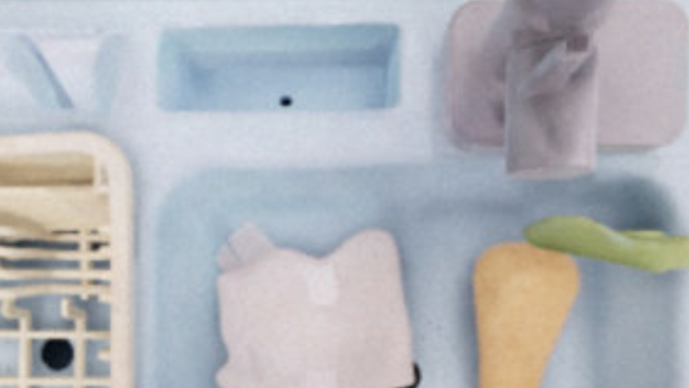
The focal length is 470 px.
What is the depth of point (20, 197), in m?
0.18
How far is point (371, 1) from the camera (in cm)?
18.3
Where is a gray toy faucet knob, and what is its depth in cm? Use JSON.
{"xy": [540, 119], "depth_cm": 13.2}
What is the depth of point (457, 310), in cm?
23.8
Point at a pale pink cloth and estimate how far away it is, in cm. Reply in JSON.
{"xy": [270, 300], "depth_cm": 22.6}
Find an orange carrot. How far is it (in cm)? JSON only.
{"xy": [523, 300], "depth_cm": 19.9}
